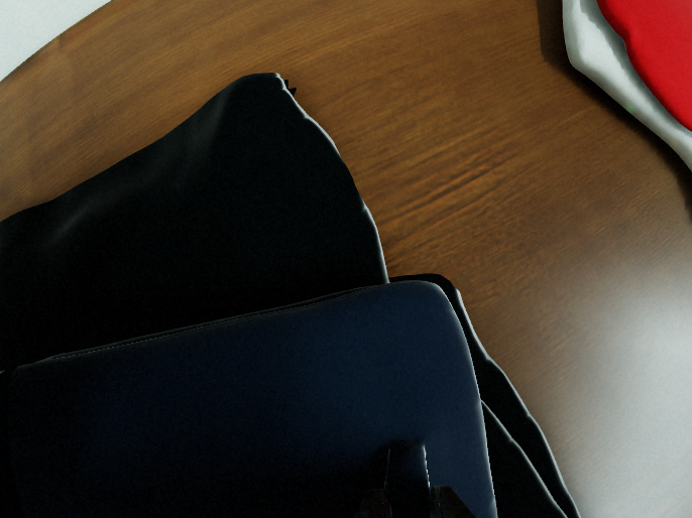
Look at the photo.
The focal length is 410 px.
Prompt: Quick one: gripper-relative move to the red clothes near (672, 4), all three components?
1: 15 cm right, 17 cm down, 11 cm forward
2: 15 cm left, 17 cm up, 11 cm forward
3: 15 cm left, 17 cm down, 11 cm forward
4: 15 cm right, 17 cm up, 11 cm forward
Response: 4: 15 cm right, 17 cm up, 11 cm forward

